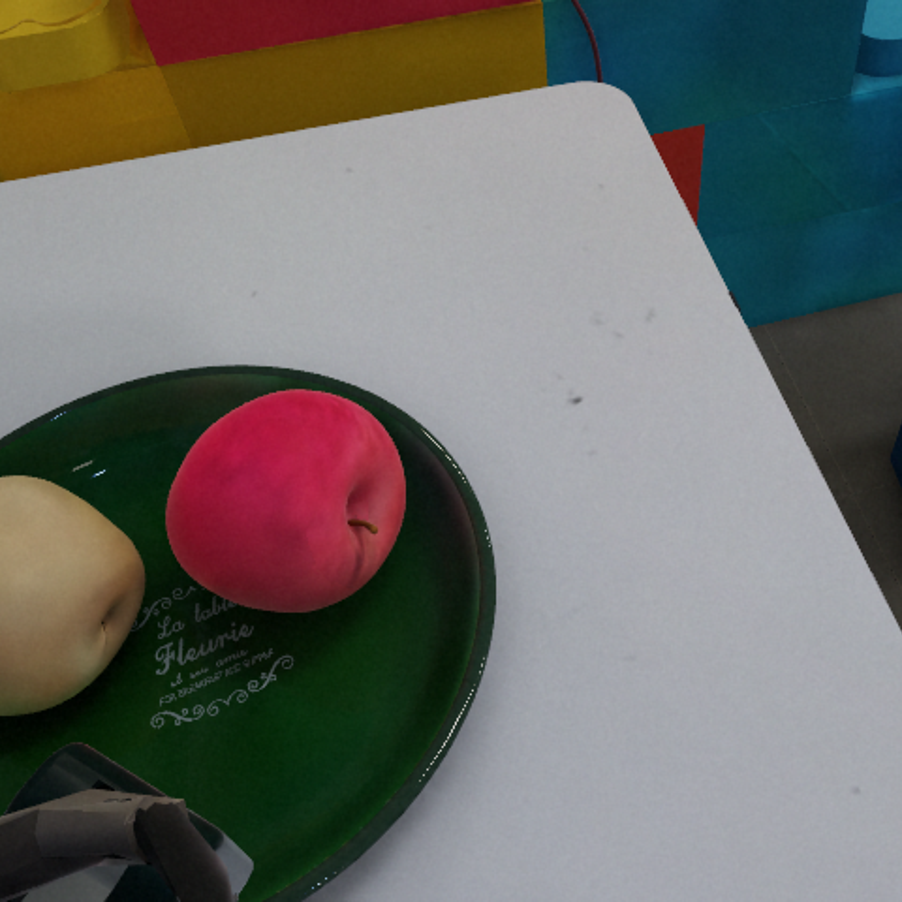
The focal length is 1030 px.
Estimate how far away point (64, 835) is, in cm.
8.5
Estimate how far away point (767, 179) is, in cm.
105.7
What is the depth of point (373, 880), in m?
0.33
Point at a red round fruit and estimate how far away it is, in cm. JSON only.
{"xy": [301, 463], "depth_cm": 32.7}
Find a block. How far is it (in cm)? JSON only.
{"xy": [878, 123], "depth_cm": 104.0}
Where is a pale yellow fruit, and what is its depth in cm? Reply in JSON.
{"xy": [68, 598], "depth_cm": 33.4}
